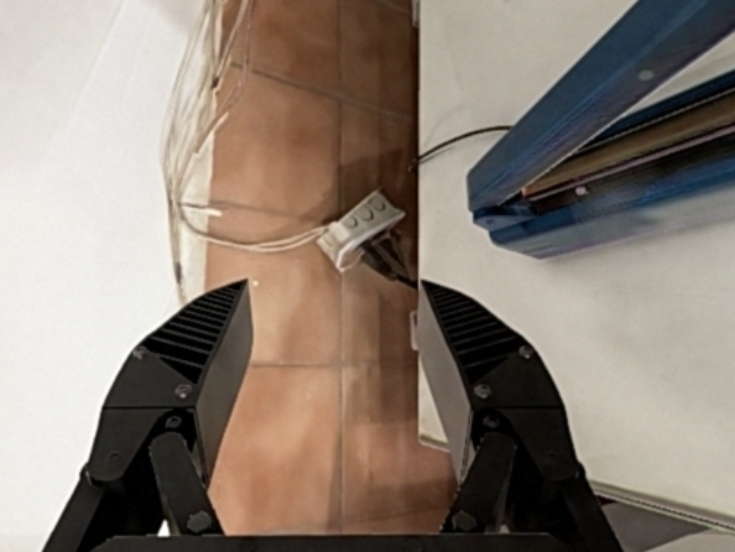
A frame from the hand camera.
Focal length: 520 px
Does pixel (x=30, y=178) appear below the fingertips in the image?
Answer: no
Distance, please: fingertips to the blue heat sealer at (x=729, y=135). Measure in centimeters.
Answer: about 25 centimeters
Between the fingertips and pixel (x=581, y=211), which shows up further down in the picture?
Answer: the fingertips
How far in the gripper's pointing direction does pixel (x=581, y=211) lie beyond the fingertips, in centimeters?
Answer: about 17 centimeters
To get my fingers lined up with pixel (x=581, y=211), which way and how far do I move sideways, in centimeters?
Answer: 17 centimeters right
